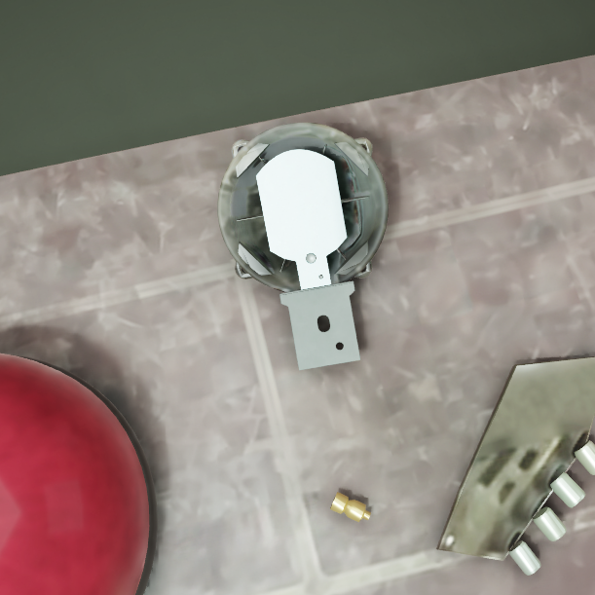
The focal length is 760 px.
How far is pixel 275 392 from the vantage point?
36.2 centimetres

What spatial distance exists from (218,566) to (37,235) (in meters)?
0.18

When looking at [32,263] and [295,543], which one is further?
[32,263]

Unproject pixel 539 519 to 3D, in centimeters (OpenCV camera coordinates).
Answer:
(10.6, 9.7, 33.4)

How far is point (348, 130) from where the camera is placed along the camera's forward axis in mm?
400

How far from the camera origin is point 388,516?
1.135 ft

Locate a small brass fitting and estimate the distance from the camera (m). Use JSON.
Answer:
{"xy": [355, 508], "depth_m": 0.338}

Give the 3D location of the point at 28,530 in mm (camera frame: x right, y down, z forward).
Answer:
(-96, 83, 271)

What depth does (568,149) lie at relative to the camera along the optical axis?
39.7 cm

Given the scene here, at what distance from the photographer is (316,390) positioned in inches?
14.25

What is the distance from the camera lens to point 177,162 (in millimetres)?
396

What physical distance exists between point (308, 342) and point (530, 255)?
12.2 centimetres

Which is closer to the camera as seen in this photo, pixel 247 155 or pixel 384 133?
pixel 247 155

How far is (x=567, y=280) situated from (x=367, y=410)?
119 millimetres

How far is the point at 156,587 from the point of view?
13.30 inches

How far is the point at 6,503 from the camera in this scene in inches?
10.67

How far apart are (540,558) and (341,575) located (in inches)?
3.53

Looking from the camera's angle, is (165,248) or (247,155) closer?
(247,155)
